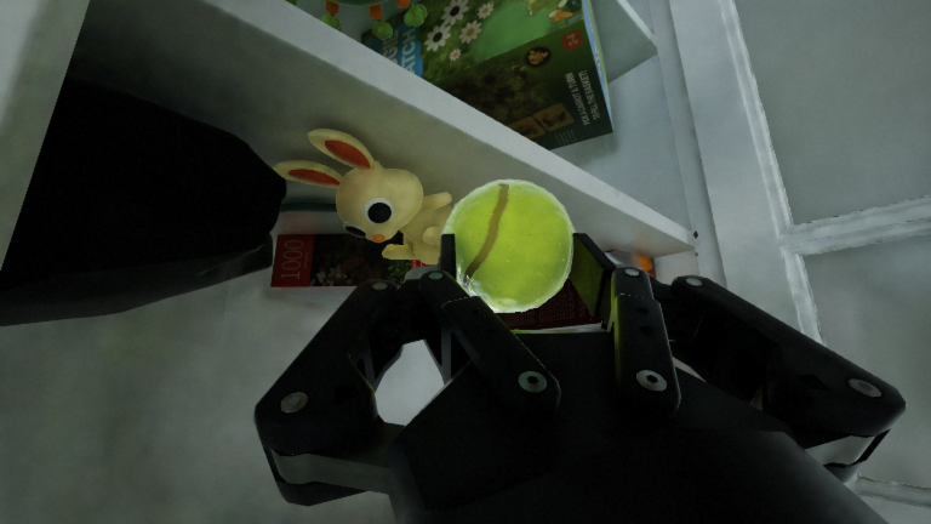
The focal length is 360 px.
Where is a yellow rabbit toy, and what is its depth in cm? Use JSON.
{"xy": [405, 209], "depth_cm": 22.6}
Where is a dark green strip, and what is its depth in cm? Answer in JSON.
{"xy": [320, 209], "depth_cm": 29.2}
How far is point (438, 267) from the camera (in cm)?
13.9
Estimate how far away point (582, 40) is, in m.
0.34
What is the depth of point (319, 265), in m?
0.36
